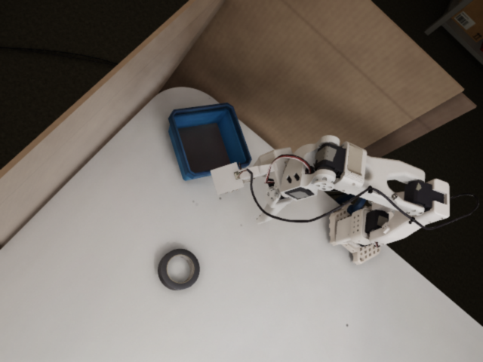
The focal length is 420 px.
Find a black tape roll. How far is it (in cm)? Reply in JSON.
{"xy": [163, 267], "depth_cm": 61.0}
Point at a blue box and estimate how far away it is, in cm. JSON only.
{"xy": [204, 146], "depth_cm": 71.6}
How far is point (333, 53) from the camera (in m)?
0.565
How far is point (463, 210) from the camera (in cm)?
202.5
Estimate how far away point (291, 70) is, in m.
0.625
